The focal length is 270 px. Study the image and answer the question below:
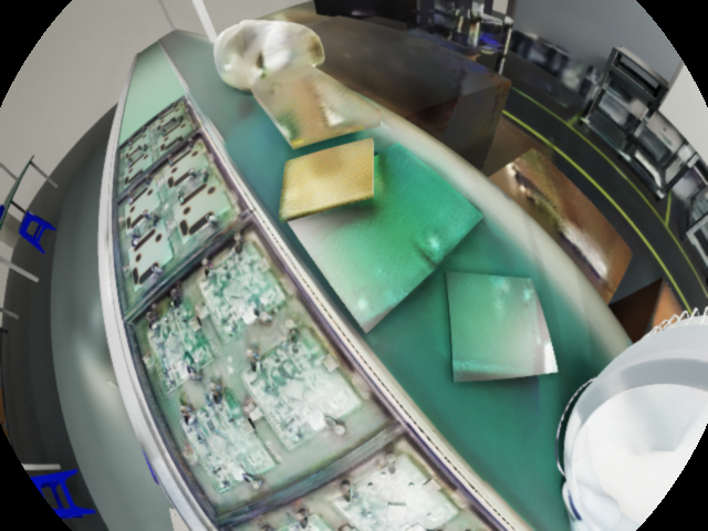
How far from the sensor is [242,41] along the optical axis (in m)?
0.43

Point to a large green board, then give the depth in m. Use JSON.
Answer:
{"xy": [395, 249], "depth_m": 0.282}

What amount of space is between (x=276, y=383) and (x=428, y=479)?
0.19 m

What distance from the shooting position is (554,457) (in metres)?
0.18

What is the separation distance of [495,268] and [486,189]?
11.7 cm

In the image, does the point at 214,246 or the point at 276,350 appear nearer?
the point at 276,350

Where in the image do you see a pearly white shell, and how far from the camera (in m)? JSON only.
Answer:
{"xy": [248, 49], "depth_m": 0.426}

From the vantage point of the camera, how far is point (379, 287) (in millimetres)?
268

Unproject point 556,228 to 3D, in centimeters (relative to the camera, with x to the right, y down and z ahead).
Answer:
(45.5, -8.3, 47.5)

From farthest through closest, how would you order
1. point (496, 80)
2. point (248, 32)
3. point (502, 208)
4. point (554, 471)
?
point (496, 80)
point (248, 32)
point (502, 208)
point (554, 471)

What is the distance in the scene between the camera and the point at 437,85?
0.56 meters

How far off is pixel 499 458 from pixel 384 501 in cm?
12.6

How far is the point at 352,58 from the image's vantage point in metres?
0.68

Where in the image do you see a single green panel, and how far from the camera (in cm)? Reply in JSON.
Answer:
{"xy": [480, 312], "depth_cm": 25.5}

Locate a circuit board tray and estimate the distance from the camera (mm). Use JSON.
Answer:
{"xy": [253, 321], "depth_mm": 289}

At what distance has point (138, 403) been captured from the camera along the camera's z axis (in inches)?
9.75

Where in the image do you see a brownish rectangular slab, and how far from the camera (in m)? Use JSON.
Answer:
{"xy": [320, 107], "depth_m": 0.382}

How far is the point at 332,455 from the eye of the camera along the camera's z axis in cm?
22.2

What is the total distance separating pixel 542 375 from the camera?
22.3 centimetres

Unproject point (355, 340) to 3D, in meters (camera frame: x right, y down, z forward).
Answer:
(0.002, 0.075, 0.262)

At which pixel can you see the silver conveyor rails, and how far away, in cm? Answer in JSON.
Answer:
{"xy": [153, 453], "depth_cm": 21.8}

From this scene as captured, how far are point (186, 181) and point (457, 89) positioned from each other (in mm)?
670

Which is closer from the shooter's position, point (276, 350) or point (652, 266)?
point (276, 350)
